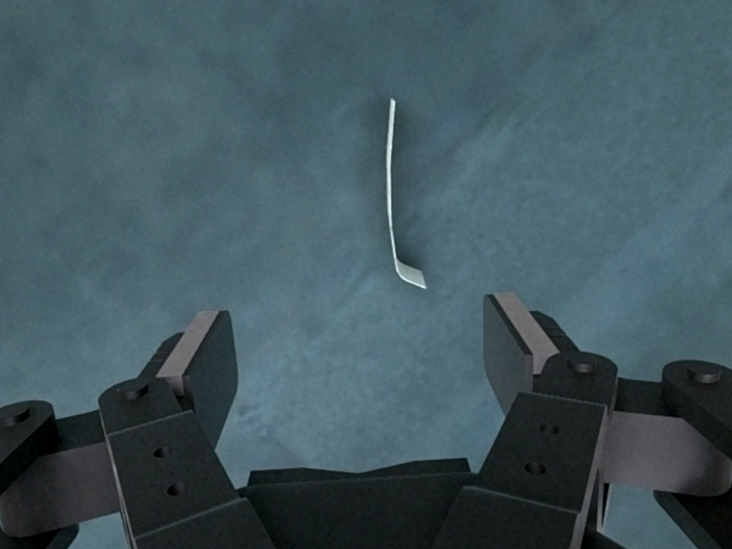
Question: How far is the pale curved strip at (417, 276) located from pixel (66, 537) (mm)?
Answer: Close to 146 mm.

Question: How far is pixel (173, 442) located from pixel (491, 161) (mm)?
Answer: Close to 169 mm.

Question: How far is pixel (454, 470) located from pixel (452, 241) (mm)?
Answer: Close to 153 mm.

